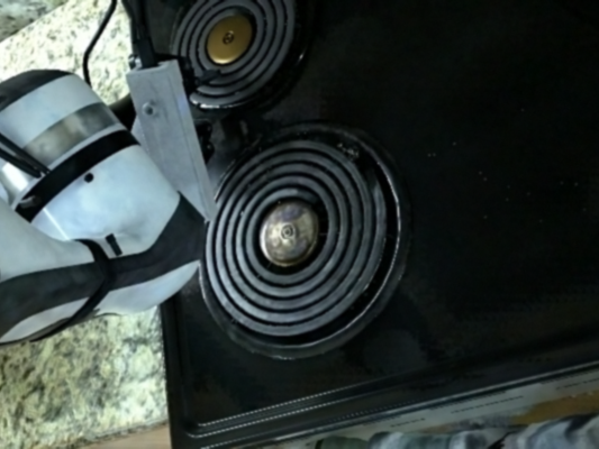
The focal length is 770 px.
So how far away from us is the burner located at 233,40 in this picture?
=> approx. 31.4 inches
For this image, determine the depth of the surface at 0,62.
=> approx. 44.1 inches
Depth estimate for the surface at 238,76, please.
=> approx. 30.7 inches
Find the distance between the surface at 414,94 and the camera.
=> approx. 27.4 inches
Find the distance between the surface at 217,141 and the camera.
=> approx. 31.6 inches
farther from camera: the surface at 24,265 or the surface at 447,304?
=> the surface at 447,304
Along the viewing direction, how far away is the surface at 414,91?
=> approx. 27.5 inches
